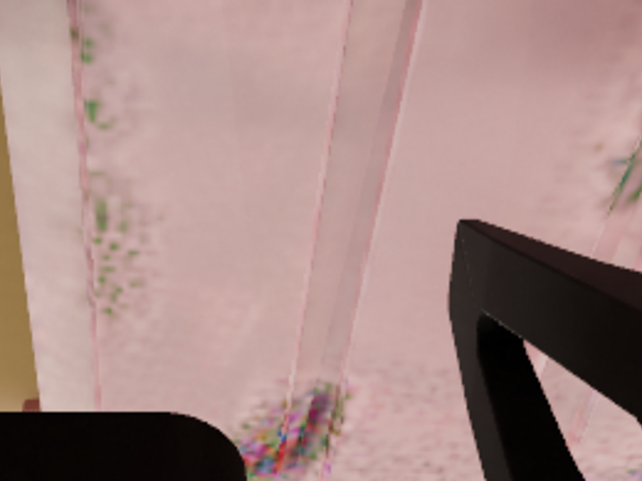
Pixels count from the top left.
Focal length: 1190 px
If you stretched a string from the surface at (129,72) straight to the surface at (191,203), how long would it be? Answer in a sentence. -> In the real scene, the surface at (129,72) and the surface at (191,203) are separated by 30 millimetres, point to point.
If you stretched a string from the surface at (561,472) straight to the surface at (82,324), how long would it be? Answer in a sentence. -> In the real scene, the surface at (561,472) and the surface at (82,324) are separated by 101 millimetres, point to point.
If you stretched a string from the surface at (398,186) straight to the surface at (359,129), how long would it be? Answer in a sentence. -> In the real scene, the surface at (398,186) and the surface at (359,129) are separated by 13 millimetres, point to point.
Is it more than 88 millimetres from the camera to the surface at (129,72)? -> Yes.
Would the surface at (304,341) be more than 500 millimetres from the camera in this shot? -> No.
